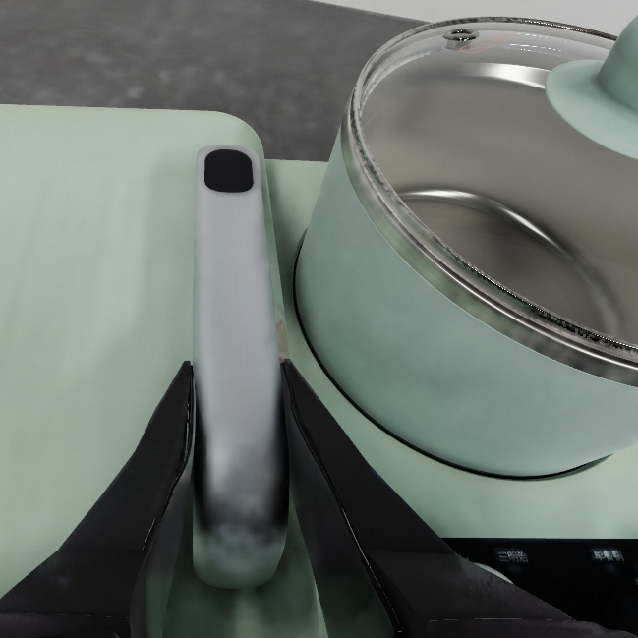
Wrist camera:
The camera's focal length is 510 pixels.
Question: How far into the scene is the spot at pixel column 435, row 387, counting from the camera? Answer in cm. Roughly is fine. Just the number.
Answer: 18

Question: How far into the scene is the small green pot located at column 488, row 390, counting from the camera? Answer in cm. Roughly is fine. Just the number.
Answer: 17

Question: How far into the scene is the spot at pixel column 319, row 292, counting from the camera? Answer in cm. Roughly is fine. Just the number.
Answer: 20

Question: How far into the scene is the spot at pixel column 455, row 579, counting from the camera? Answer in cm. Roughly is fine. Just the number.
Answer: 9

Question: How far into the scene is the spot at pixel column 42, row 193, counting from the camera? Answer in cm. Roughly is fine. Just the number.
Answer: 19

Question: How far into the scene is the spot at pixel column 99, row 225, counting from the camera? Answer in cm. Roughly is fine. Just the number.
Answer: 18

